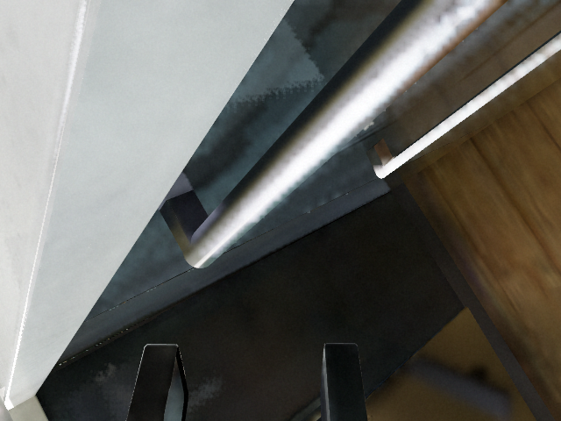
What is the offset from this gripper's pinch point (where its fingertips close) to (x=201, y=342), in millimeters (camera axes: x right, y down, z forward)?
(-112, 160, 641)

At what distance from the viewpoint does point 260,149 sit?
0.238m

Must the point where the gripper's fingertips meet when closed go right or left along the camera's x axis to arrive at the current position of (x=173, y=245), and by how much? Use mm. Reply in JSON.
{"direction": "left", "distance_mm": 64}

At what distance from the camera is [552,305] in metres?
1.034

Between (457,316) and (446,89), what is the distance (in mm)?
759

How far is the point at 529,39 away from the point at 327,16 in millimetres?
251

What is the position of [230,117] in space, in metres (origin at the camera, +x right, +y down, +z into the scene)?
(-0.018, -0.032, 0.179)

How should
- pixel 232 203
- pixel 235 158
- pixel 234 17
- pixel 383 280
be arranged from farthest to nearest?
1. pixel 383 280
2. pixel 235 158
3. pixel 232 203
4. pixel 234 17

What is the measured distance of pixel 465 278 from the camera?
1172mm

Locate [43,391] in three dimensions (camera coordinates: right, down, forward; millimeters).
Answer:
(-298, 228, 644)

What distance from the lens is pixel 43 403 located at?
0.639 m

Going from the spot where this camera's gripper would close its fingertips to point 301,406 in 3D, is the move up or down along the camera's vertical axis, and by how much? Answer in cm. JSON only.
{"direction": "down", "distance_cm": 26.7}

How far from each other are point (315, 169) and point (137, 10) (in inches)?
3.81

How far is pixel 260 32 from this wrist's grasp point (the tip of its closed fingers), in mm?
73

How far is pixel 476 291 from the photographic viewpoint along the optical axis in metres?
1.163

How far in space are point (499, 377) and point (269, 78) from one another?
1.004 meters

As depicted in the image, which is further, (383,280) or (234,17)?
(383,280)

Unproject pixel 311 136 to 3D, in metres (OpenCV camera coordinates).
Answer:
(0.009, -0.021, 0.142)

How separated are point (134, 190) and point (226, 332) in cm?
68.4

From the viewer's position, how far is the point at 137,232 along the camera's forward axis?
0.168 m

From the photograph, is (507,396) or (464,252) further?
(464,252)

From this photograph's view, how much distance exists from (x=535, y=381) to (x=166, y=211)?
1.150 metres

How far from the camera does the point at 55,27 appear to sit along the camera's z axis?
66 mm

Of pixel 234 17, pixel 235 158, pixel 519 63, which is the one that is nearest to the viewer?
pixel 234 17

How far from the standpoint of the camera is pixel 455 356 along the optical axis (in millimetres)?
965

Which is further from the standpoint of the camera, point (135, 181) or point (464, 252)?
point (464, 252)

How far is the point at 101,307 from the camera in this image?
41.1 centimetres
